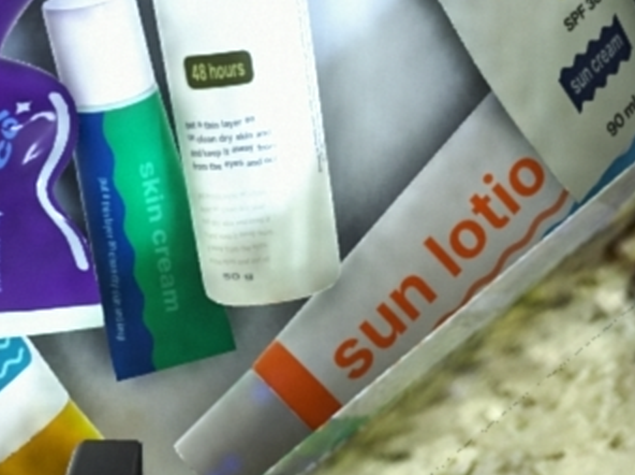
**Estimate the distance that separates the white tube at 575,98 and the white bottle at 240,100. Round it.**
4 in.

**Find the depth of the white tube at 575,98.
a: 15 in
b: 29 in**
a: 15 in

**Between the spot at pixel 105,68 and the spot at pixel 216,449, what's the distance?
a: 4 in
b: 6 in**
a: 4 in

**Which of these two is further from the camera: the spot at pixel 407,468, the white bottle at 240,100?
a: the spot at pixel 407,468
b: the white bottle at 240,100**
b: the white bottle at 240,100

